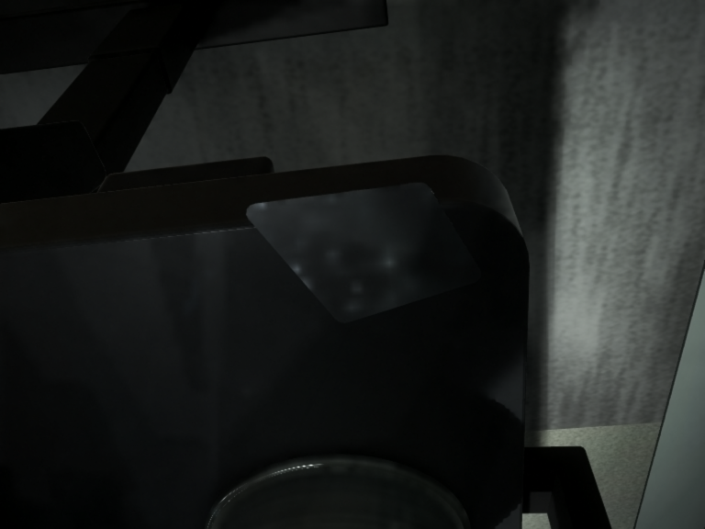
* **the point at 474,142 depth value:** 110.6 cm.
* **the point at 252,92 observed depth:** 104.9 cm.
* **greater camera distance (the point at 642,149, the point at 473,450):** The point at 642,149.
